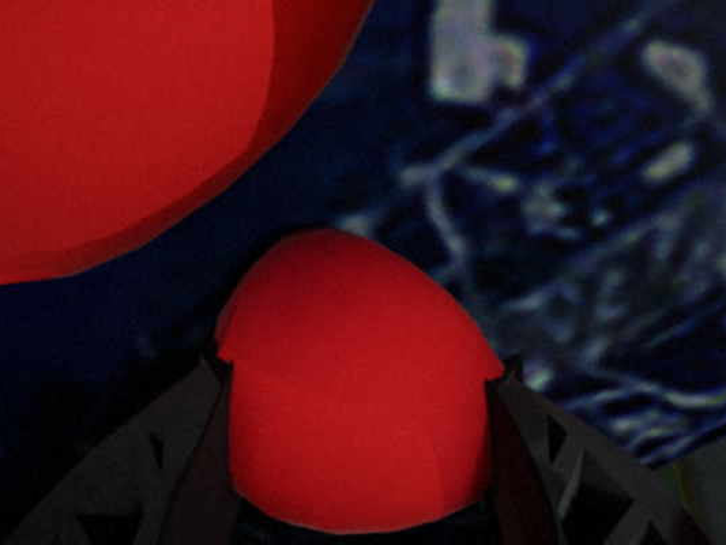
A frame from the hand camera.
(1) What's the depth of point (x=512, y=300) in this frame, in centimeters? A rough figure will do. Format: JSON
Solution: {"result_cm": 20}
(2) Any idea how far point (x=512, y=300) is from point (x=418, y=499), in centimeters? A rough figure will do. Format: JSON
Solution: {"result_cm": 7}
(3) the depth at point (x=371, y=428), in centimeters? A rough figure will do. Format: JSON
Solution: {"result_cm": 13}
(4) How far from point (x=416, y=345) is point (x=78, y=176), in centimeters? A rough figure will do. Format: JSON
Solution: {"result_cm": 5}
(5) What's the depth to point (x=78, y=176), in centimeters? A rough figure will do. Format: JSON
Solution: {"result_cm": 12}
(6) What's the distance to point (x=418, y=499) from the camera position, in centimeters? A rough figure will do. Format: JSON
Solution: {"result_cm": 13}
